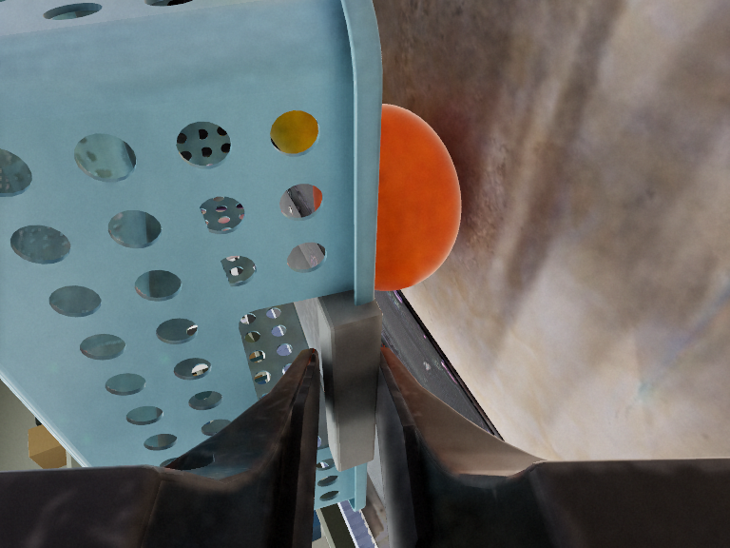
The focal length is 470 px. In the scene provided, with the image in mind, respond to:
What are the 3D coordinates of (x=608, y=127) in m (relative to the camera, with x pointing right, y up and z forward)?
(0.071, 0.042, 0.136)

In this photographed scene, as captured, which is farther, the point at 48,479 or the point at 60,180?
the point at 60,180

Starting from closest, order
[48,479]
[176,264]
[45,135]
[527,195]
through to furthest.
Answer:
1. [48,479]
2. [45,135]
3. [176,264]
4. [527,195]

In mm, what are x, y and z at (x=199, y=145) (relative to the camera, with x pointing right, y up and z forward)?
(-128, 99, 363)

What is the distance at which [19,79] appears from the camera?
0.222 feet

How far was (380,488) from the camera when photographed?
2.163 feet

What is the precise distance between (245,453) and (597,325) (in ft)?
0.438

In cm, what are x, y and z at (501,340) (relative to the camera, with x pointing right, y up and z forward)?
(6.4, -3.1, 21.9)

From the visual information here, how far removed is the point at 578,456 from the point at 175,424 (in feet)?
0.514

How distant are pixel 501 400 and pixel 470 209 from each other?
0.318ft

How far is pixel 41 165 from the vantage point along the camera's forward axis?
0.246 feet

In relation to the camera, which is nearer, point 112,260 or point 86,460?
point 112,260

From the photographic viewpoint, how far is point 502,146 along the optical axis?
17.9 centimetres

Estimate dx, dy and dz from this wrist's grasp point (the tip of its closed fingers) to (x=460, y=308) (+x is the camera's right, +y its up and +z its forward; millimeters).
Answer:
(55, 4, 103)

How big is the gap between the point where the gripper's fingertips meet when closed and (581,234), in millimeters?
86

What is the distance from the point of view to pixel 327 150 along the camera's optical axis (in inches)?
3.49

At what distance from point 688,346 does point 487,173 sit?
9.5cm

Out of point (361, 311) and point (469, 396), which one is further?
point (469, 396)

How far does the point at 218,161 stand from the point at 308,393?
0.313 meters

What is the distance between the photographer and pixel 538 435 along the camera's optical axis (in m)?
0.214

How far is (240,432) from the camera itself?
0.276 ft

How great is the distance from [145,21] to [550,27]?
121 mm

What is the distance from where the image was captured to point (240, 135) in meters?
0.082

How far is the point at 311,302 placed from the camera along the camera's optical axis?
0.716m

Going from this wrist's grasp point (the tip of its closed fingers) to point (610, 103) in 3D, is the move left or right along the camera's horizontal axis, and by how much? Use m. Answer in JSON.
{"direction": "right", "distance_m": 0.075}

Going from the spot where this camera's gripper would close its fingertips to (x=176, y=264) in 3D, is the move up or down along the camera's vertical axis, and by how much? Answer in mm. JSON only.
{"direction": "up", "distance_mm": 24}

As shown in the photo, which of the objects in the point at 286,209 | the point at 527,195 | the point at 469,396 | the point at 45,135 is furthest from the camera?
the point at 286,209
